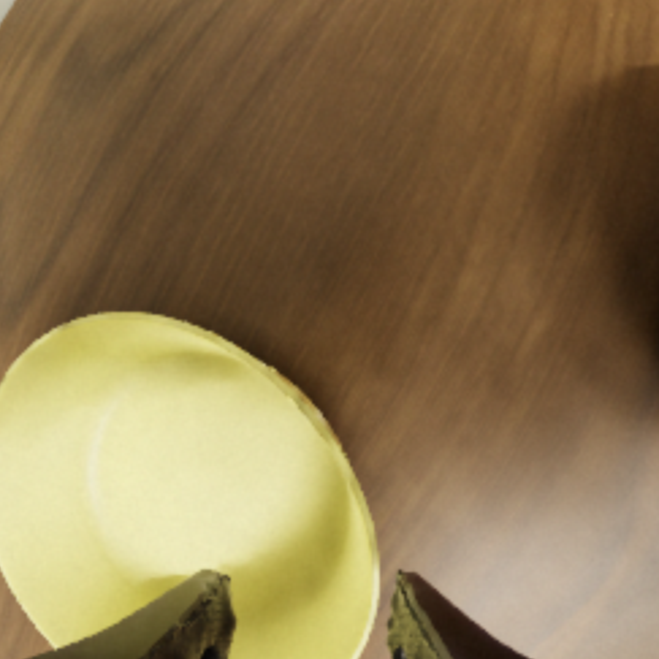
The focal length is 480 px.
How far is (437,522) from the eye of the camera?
0.458 feet

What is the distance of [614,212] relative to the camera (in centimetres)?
12.8

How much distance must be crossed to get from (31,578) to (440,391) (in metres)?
0.143

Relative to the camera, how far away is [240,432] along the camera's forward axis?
0.476 feet

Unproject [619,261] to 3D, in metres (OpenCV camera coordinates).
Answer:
(0.088, -0.022, 0.128)

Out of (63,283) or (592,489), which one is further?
(63,283)

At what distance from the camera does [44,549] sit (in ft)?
0.425

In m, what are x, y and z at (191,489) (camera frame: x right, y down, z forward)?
(-0.046, 0.052, 0.149)

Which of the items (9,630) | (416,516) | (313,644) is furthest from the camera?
(9,630)

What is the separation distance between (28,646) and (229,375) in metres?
0.192

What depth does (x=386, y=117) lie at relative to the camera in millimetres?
139

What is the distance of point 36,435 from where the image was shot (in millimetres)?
130

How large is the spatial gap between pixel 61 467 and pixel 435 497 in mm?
124

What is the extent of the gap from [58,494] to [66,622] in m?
0.044

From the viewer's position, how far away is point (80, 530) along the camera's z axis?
14.5 cm

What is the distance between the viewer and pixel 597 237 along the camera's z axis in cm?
12.9

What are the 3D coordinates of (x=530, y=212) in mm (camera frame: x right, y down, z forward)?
(59, -35, 133)

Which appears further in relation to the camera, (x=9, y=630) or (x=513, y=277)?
(x=9, y=630)

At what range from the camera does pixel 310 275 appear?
144mm

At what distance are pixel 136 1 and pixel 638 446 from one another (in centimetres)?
24.3

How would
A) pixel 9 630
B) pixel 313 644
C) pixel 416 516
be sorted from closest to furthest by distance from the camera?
pixel 313 644 < pixel 416 516 < pixel 9 630

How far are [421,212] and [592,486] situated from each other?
3.93 inches

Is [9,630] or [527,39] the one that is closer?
[527,39]
